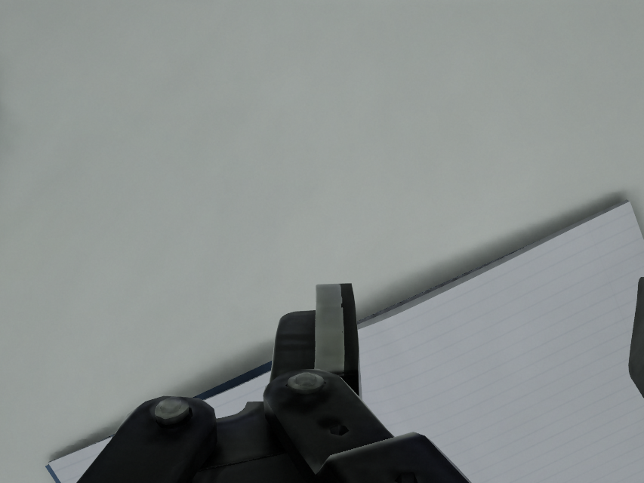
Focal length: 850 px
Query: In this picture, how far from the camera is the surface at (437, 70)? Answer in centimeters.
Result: Approx. 42.9 cm
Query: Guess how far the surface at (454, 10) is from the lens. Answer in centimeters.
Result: Approx. 42.1 cm
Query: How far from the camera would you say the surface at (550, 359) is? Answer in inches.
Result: Approx. 18.5 in
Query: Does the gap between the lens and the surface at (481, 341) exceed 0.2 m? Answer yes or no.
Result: Yes
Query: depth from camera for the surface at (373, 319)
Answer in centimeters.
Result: Approx. 45.8 cm
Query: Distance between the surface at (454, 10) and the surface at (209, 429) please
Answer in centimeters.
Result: Approx. 34.9 cm
